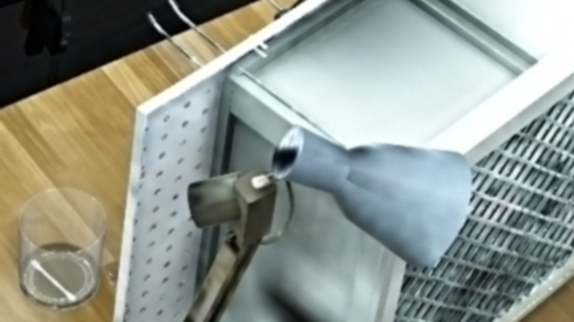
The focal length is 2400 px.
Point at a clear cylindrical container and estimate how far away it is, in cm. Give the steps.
Pixel: (49, 228)
Endpoints: (60, 311), (63, 187)
Size in pixels = √((63 - 60)² + (311 - 187)²) = 124 px
True size ≈ 12.4 cm
Depth = focal length × true size / size in pixels = 2400 × 12.4 / 124 = 240.0 cm
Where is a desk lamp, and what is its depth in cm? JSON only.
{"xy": [413, 206], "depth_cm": 198.1}
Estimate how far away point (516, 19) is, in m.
2.292
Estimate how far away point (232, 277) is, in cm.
207.8
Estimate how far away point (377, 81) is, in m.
2.199
